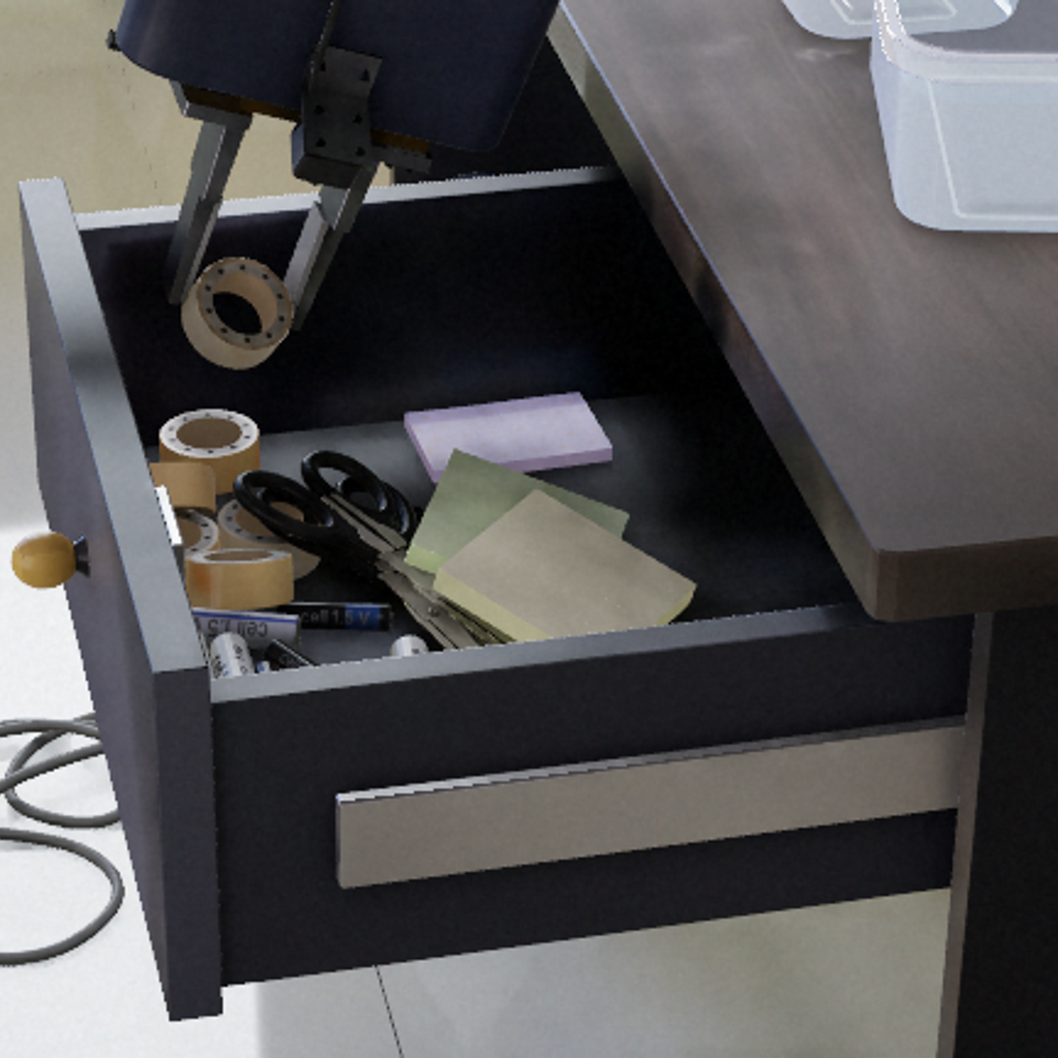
<question>Is the breadth of the beige tape roll at (202, 329) smaller than 0.08 metres?</question>
<answer>Yep</answer>
